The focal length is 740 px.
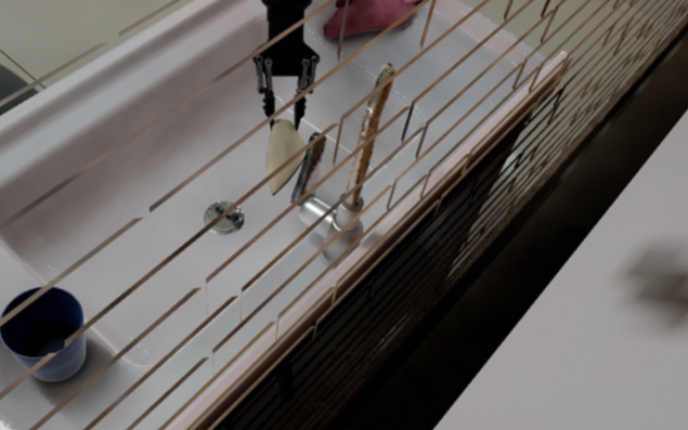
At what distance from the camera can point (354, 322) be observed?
5.099 feet

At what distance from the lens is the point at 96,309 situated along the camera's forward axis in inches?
40.16

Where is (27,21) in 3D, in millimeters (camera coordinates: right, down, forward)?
(-926, -568, 2177)

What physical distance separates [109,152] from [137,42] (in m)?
0.822

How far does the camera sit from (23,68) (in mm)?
2074

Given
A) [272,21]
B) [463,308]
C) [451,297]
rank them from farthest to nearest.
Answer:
1. [463,308]
2. [451,297]
3. [272,21]

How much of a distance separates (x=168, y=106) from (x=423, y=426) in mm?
931

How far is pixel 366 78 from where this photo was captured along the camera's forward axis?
3.812ft

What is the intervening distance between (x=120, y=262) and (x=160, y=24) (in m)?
0.361

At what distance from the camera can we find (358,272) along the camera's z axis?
0.908 metres

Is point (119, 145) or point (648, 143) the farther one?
point (648, 143)

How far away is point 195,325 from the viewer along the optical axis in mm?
1036

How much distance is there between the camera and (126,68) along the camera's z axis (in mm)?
1082

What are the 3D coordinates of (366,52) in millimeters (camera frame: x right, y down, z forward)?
(36, -258, 1182)

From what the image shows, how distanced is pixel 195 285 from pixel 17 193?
0.269 meters

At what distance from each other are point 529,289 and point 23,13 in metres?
1.646

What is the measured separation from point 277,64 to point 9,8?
1.529 metres

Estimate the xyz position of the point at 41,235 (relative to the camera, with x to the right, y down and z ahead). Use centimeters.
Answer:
(-42.7, 2.9, 105.0)

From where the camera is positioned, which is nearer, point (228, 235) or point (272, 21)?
point (272, 21)

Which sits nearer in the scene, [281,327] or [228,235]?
[281,327]

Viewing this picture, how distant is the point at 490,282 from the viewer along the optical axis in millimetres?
1884

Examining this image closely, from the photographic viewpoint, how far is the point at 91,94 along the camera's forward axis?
105.2 centimetres

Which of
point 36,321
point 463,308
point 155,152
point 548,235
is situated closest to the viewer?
point 36,321
